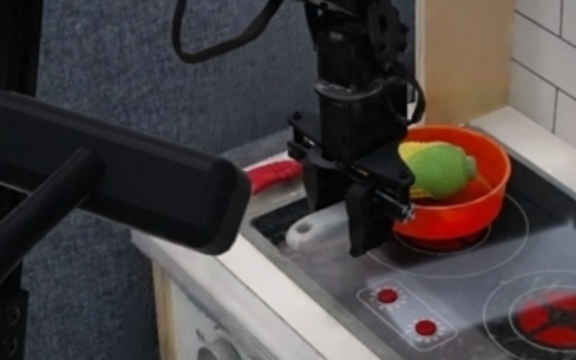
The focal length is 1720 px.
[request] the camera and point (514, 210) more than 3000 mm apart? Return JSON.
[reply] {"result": false}
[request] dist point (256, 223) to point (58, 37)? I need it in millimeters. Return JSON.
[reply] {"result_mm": 218}
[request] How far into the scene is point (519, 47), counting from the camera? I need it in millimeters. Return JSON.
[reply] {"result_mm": 1165}
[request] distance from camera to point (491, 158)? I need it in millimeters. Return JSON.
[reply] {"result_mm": 1073}
